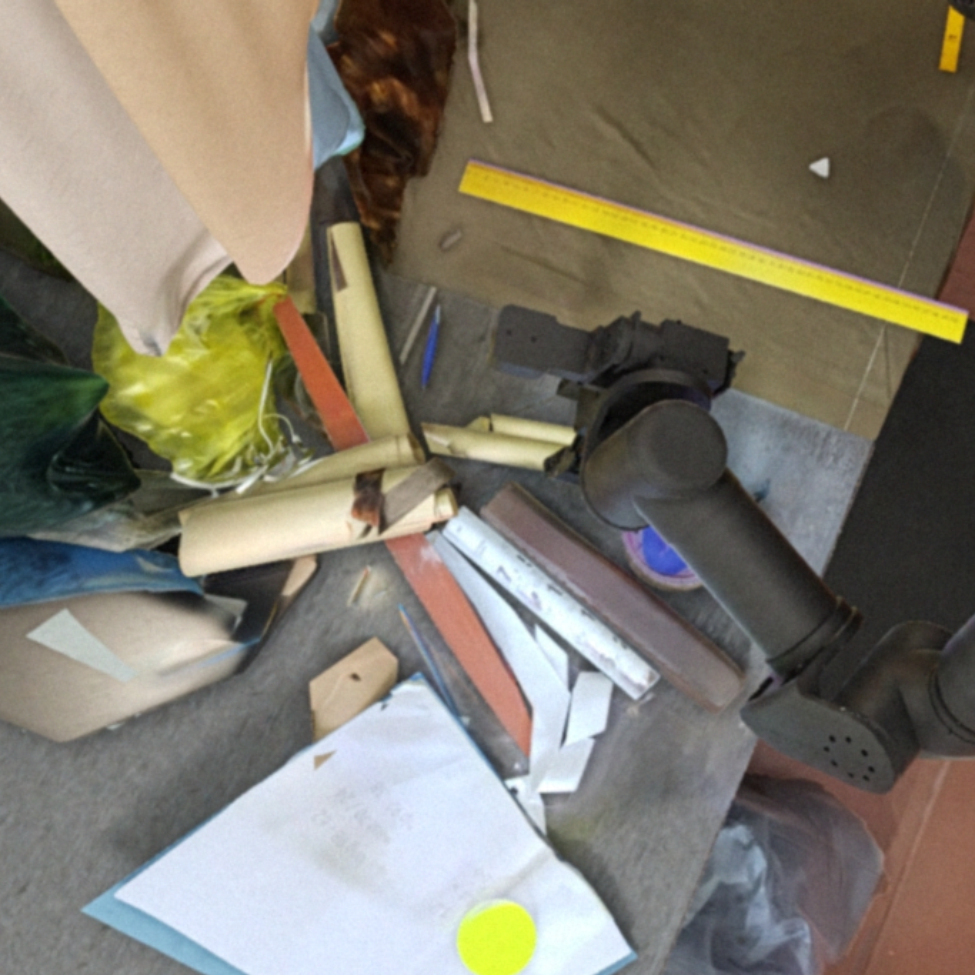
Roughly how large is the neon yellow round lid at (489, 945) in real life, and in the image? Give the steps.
True size ≈ 6.9 cm
Endpoints: (468, 967), (525, 910)
Apparent size = √((525 − 468)² + (967 − 910)²) = 81 px
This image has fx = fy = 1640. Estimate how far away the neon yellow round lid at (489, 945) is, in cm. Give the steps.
Depth = focal length × true size ÷ apparent size = 1640 × 6.9 ÷ 81 = 139.7 cm
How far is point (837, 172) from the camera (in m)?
1.642
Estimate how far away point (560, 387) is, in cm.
150.7
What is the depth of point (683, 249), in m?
1.614
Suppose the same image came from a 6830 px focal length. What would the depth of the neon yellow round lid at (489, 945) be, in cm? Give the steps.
Depth = focal length × true size ÷ apparent size = 6830 × 6.9 ÷ 81 = 581.8 cm
